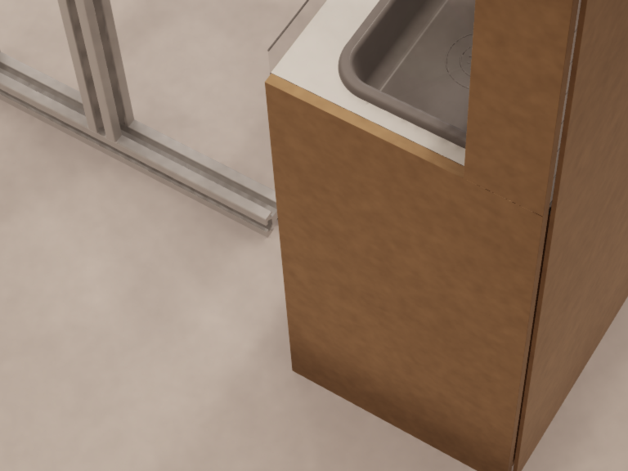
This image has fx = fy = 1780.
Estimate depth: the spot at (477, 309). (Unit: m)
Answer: 1.62 metres.
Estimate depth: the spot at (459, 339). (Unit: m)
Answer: 1.68 metres.
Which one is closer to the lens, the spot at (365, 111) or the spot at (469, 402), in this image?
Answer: The spot at (365, 111).
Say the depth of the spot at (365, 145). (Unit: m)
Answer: 1.51 metres.
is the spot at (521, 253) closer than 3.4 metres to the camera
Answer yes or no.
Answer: Yes.
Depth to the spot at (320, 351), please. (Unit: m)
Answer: 1.88 metres.
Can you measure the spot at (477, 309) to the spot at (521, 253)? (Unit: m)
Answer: 0.13 metres.
